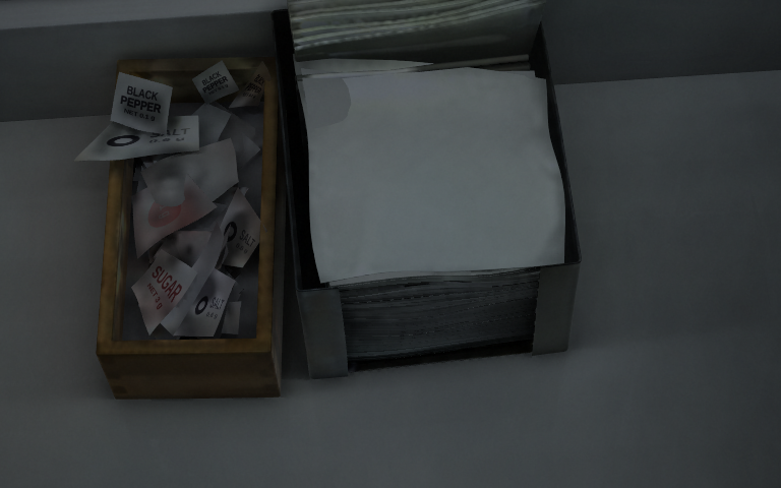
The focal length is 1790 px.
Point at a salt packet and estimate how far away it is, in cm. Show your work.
Location: (222, 284)
Opposite edges: (192, 336), (228, 276)
Span in pixels = sqrt((228 - 192)^2 + (336 - 276)^2) = 70 px
True span: about 3.6 cm
Depth = focal length * true span / span in pixels = 1790 * 3.6 / 70 = 92.1 cm
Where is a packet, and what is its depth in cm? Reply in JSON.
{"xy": [145, 228], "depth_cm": 94.4}
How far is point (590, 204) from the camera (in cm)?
100.5
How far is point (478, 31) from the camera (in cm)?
92.0
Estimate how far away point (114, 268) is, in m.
0.925
